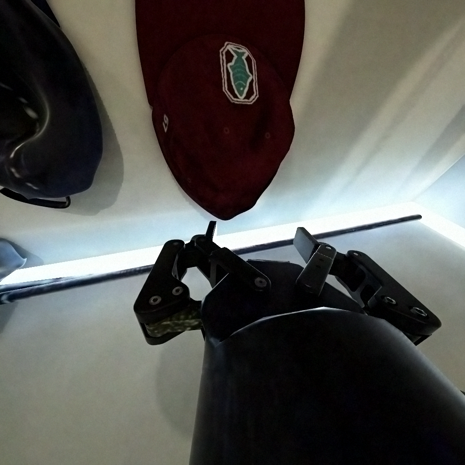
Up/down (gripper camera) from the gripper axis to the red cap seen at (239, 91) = up
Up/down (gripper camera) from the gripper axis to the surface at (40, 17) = up
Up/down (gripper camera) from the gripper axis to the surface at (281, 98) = up
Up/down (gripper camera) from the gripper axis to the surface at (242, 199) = up
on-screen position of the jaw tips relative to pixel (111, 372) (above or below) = above
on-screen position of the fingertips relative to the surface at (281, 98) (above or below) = below
